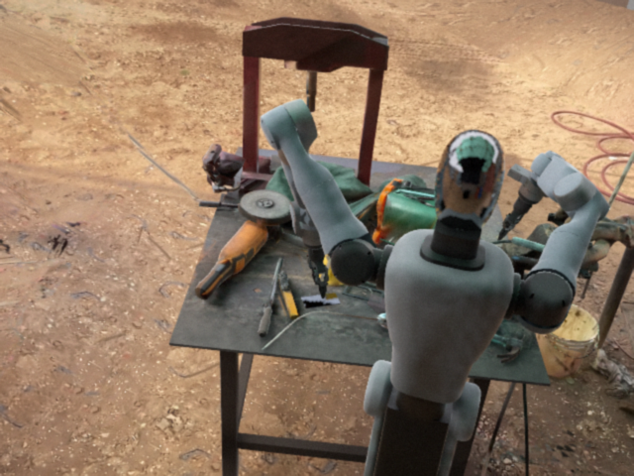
For this image, determine the depth of the orange angle grinder at pixel x=257, y=233. (in feet) Answer in JSON. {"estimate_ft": 7.3}
Q: distance between the long screwdriver at pixel x=264, y=320 and the orange angle grinder at pixel x=257, y=233 (feet)? Answer in JSON. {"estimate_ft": 1.2}
Would you say the long screwdriver at pixel x=264, y=320 sits under 10 feet away from the camera? Answer in JSON. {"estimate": true}
What depth would a depth sensor at the camera report for the rectangular glass plate at pixel x=331, y=300 (feet)? Answer in JSON. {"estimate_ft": 6.9}
